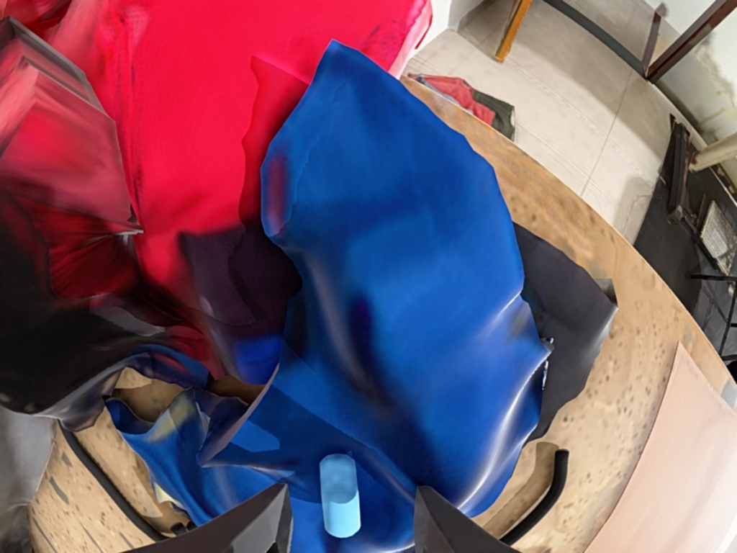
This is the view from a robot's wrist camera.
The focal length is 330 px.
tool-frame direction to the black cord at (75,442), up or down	Down.
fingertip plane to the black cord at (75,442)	4 cm.
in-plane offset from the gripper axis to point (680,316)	Right 17 cm, then up 3 cm.
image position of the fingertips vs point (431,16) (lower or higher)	Lower.
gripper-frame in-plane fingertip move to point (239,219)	Left 3 cm, then up 7 cm.
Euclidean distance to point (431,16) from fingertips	17 cm.
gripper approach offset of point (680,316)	6 cm.
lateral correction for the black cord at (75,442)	Left 15 cm.
